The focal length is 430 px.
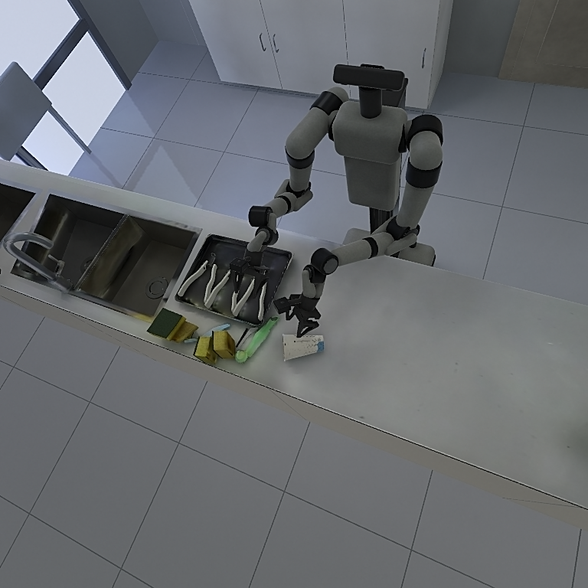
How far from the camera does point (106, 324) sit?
1.613 meters

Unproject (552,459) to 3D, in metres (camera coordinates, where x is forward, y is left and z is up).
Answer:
(1.169, -0.710, -0.455)

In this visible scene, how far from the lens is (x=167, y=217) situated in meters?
1.768

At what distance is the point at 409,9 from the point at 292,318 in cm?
176.8

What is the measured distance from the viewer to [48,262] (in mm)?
1964

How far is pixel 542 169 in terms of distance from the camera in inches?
95.73

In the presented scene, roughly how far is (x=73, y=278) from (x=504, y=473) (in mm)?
1888

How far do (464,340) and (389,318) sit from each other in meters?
0.241

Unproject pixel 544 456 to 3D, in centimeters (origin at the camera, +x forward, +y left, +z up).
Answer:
(117.5, -69.2, -44.9)

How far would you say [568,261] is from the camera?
2.191m

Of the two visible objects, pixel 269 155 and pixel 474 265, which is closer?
pixel 474 265

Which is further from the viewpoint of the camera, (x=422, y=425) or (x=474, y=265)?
(x=474, y=265)

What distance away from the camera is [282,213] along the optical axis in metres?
1.372

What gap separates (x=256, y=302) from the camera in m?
1.528

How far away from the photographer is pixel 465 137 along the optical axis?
261.8cm

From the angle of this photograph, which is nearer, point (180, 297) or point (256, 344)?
point (256, 344)

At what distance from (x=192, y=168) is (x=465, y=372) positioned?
7.617 ft
